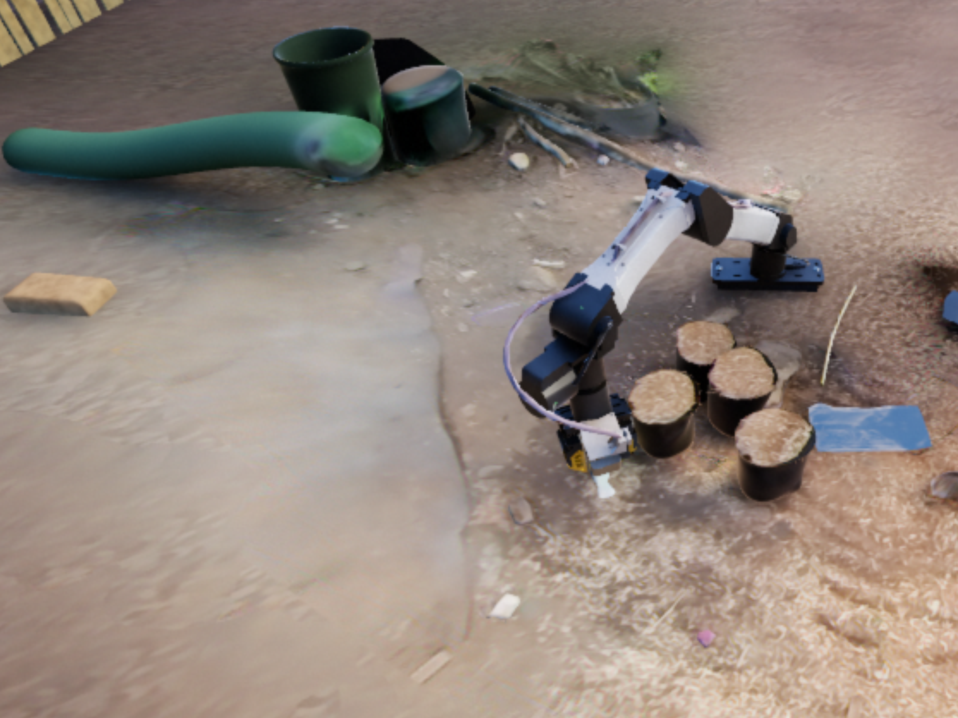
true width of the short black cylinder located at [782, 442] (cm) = 9.3
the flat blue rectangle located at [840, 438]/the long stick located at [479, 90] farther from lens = long stick
